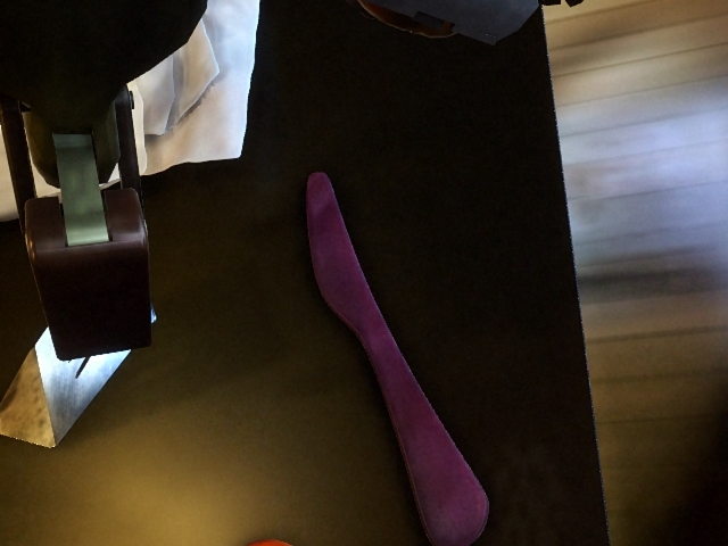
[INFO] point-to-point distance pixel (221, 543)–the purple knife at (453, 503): 96 millimeters
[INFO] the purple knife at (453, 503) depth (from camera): 274 millimeters
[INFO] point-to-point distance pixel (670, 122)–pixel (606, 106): 99 millimeters
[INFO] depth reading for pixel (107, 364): 313 millimeters
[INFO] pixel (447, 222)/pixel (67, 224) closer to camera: Pixel (67, 224)
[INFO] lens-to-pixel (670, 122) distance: 1141 millimeters
